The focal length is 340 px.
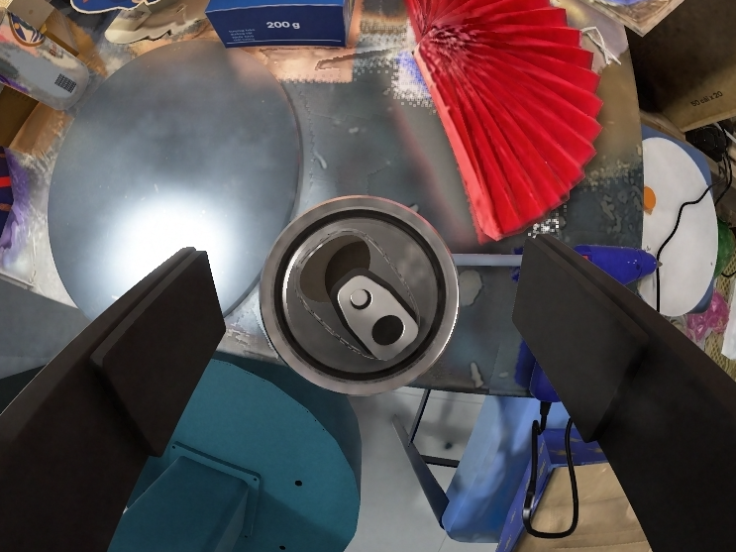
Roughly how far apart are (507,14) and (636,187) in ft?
0.575

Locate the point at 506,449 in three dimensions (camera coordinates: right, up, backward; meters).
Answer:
(0.168, -0.209, -0.353)

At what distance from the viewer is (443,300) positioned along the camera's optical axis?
0.089m

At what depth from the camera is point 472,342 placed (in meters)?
0.219

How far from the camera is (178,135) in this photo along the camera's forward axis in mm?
209

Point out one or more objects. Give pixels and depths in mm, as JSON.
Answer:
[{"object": "black power cord", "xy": [526, 519], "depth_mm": 161}, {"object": "red paper fan", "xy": [508, 159], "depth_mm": 203}, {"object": "silver can", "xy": [347, 299], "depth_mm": 85}]

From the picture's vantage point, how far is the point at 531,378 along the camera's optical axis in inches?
8.33

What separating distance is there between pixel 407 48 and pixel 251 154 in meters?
0.139

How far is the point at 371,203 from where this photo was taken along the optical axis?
0.275 ft

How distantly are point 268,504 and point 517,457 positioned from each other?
1.444ft

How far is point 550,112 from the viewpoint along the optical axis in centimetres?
19.8

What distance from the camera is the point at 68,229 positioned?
0.210 metres

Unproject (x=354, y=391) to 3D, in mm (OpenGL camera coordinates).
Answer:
(-4, -30, -84)

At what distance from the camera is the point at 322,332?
0.288ft

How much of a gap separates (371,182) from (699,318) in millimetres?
1219

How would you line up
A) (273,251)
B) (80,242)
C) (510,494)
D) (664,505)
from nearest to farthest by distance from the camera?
(664,505)
(273,251)
(80,242)
(510,494)

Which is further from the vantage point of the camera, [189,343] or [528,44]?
[528,44]
